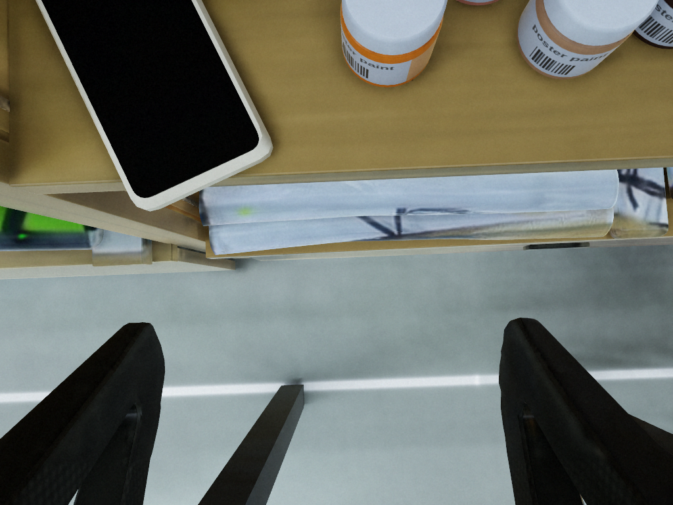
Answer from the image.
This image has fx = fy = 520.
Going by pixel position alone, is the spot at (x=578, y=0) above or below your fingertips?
Above.
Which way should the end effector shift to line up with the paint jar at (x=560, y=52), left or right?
Right.
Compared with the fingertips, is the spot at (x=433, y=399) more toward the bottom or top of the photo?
Bottom.
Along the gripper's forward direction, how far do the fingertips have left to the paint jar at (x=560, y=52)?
18.0 centimetres.
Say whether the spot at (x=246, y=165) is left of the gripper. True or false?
True.
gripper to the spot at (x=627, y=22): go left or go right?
Right.
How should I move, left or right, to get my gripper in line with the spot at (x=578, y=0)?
Right.
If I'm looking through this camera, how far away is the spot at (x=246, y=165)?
26.7 centimetres.
